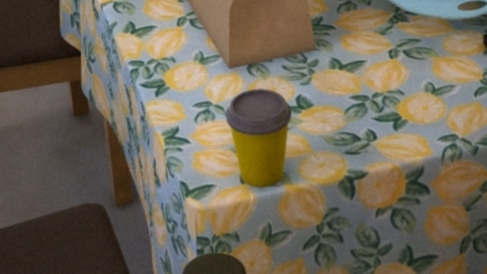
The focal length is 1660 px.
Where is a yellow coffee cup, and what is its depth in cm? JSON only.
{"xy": [266, 138], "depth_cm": 236.2}
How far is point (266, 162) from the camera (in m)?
2.389
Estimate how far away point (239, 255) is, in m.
2.441
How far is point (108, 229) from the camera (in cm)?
285.9
